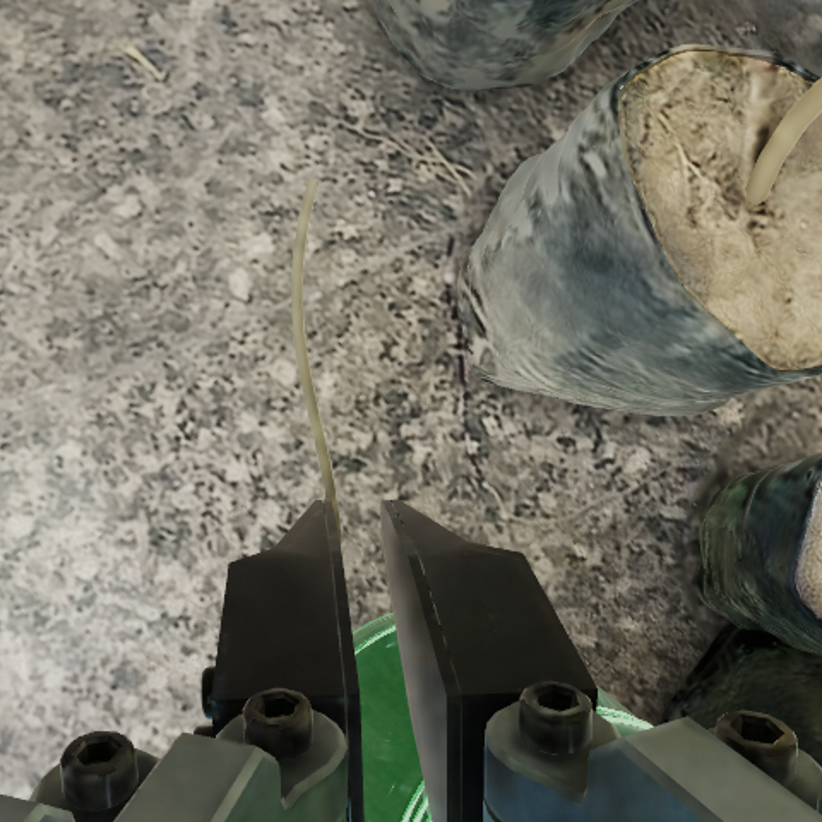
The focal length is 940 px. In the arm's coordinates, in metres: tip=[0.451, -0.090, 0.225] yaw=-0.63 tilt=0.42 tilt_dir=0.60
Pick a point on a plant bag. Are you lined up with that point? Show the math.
Plant bag: pixel (668, 245)
Going straight down, the gripper lands at: (236, 509)
Offset right in the image: about 0.119 m
Offset up in the image: about 0.072 m
Image right, in the arm's axes = (cos(yaw), sin(yaw)) = (cos(-0.63), sin(-0.63)) = (0.808, -0.589)
Image up, in the arm's axes = (-sin(yaw), cos(yaw)) = (0.589, 0.808)
Move = offset right * image right + offset up * image up = 0.119 * (0.808, -0.589) + 0.072 * (0.589, 0.808) = (0.139, -0.012) m
New position = tip + move = (0.451, -0.090) + (0.139, -0.012) = (0.590, -0.102) m
Length of the move = sqrt(0.139^2 + (-0.012)^2) = 0.140 m
Lined up (within 0.02 m)? 0.140 >= 0.02, so no
